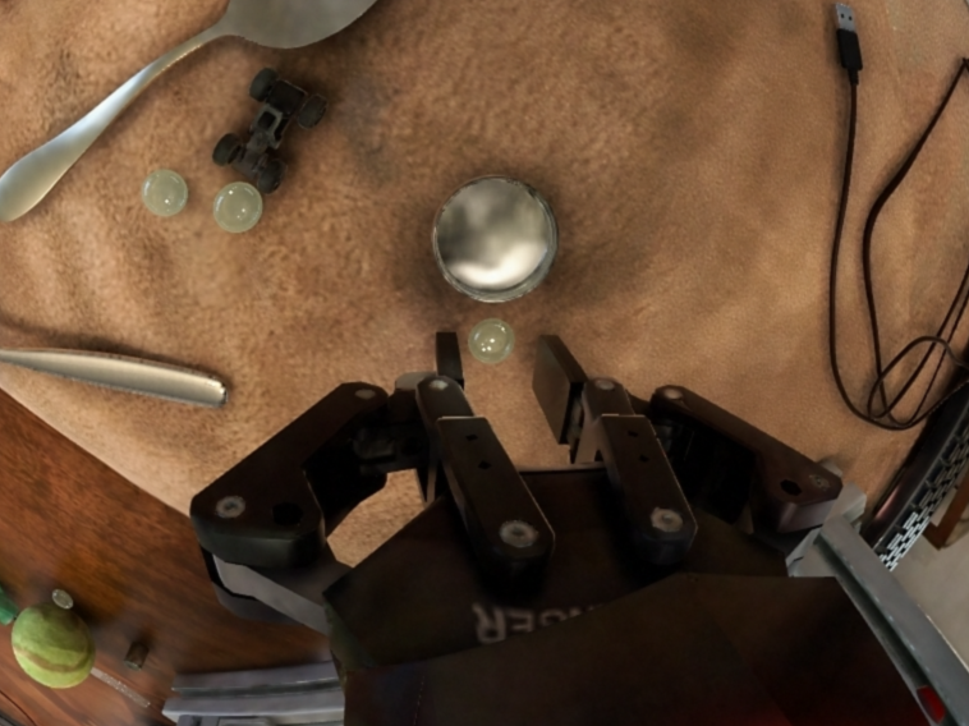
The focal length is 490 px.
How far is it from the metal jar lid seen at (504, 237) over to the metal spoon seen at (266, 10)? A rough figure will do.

11 cm.

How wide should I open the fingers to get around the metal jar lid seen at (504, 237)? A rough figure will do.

4 cm.

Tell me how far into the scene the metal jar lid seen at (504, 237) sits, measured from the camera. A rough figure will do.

17 cm.

